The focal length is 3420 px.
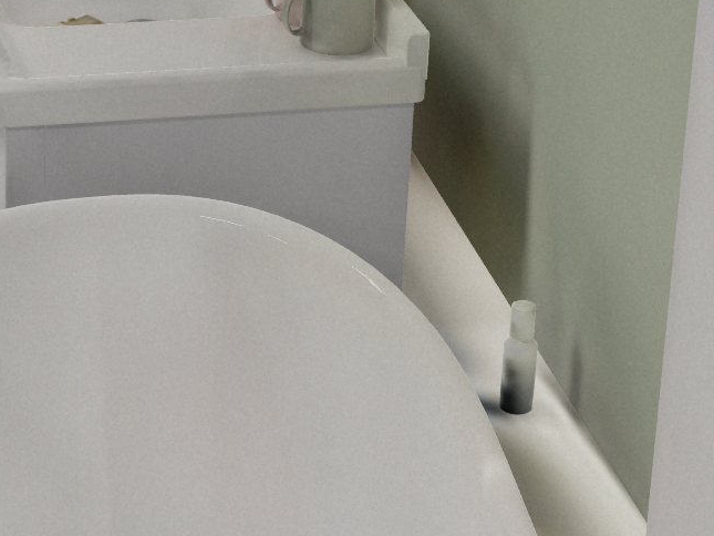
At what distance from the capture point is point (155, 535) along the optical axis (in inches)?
146.83

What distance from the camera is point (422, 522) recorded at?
356.6cm

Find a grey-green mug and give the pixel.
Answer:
(332, 17)

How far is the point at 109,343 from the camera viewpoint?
145.80 inches

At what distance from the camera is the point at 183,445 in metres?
3.726

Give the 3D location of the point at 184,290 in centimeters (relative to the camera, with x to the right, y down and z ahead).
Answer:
(-18.8, 2.5, 371.2)

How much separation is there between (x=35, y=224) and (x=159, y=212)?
136 mm

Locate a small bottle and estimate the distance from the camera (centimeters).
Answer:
[509,400], 377.1 centimeters

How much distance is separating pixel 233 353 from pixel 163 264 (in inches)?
4.86

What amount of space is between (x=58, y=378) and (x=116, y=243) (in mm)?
159

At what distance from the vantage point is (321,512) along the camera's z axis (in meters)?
3.690

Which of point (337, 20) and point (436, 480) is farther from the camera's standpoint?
point (337, 20)

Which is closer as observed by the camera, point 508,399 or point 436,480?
point 436,480

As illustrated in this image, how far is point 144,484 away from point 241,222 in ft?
1.003

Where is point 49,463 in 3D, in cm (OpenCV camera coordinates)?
(-33.3, 21.1, 369.1)

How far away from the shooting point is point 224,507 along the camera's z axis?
3.730m

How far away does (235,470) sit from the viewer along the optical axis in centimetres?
372.4

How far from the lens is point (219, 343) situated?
371.6 centimetres
